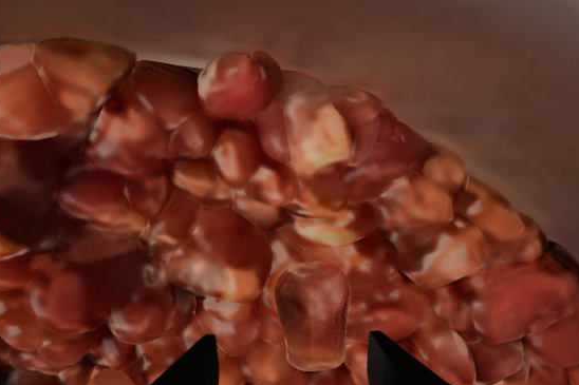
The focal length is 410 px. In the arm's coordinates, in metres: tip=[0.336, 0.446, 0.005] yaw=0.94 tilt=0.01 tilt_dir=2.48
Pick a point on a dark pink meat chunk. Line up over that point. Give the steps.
Dark pink meat chunk: pixel (323, 329)
Where the gripper would land: (291, 331)
Offset right in the picture ≈ 0.009 m
Offset up in the picture ≈ 0.001 m
Picture right, in the arm's axes = (cos(yaw), sin(yaw)) = (cos(0.94), sin(0.94)) = (0.590, 0.808)
Picture up, in the arm's axes = (-sin(yaw), cos(yaw)) = (-0.808, 0.590)
Move = offset right × picture right + offset up × picture up = 0.009 × (0.590, 0.808) + 0.001 × (-0.808, 0.590) = (0.005, 0.008) m
Target = tip + move = (0.336, 0.446) + (0.005, 0.008) = (0.341, 0.454) m
Distance to move = √(0.005² + 0.008²) = 0.009 m
Lined up before moving (within 0.02 m)? 0.009 < 0.02, so yes
